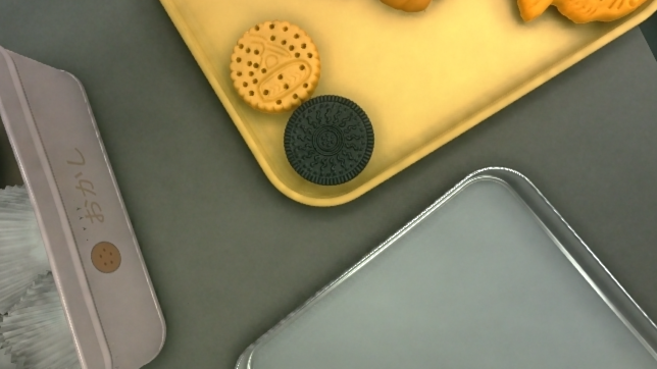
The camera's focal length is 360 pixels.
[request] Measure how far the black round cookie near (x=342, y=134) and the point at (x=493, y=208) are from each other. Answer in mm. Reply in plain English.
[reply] Roughly 89 mm in a straight line.
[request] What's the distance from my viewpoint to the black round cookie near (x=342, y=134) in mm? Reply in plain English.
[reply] The depth is 181 mm.
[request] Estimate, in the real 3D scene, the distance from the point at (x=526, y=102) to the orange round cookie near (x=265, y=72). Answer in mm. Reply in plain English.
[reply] My estimate is 137 mm.
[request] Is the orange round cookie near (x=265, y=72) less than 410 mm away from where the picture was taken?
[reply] yes
